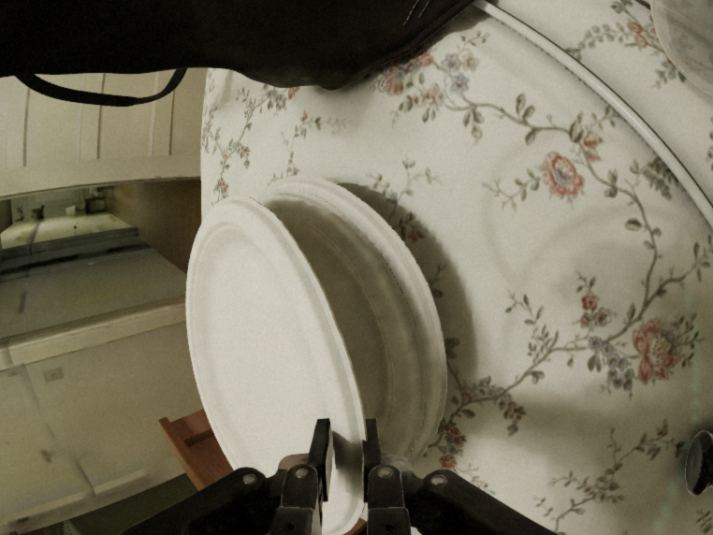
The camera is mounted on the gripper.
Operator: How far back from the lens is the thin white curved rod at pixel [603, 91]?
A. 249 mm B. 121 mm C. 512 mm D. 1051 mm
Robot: B
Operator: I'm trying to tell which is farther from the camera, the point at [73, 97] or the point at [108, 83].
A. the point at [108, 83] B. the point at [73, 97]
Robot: A
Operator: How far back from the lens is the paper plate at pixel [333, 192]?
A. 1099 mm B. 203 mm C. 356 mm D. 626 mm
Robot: B
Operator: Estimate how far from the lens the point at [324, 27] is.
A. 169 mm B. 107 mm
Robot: A
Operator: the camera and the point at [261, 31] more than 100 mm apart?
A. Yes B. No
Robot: A
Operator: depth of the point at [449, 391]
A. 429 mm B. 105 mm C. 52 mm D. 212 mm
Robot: D
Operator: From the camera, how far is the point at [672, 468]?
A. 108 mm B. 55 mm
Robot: A
